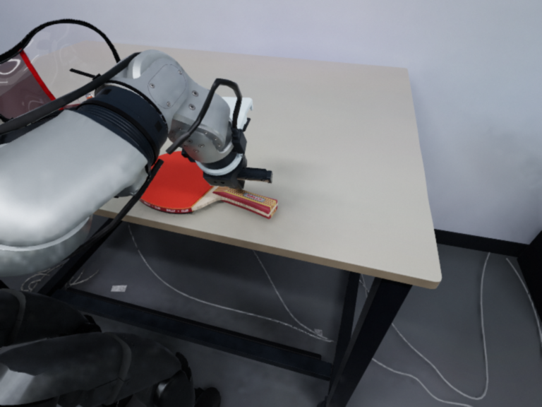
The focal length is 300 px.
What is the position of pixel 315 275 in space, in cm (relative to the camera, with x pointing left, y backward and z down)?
(-18.7, -128.6, 30.7)

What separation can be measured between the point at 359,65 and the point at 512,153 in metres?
0.646

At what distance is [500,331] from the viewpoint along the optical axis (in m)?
1.108

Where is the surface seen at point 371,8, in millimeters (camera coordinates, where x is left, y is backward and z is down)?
(-300, -905, -581)

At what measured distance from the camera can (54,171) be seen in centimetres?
17.3

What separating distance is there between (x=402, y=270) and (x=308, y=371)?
0.735m

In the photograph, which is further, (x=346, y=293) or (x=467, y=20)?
(x=346, y=293)

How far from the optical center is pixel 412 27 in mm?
911

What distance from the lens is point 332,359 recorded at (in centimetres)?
103.5

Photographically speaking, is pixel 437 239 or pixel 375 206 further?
pixel 437 239

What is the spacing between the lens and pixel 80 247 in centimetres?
23.7

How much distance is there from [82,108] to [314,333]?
107.6 cm

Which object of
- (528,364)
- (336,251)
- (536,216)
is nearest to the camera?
(336,251)

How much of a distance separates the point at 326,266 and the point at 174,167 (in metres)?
0.959

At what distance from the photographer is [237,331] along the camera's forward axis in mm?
1108

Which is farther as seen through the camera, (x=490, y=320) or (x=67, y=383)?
(x=490, y=320)

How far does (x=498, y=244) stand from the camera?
1340 millimetres

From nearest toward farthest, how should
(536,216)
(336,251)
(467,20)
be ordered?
(336,251) → (467,20) → (536,216)

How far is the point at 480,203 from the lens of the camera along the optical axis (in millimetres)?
1238

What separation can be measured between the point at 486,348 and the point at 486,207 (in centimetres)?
54.1

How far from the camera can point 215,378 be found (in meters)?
0.991

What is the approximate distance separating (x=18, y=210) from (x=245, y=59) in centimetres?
97.7

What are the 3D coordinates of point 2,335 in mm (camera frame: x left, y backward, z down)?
(490, -553, 240)
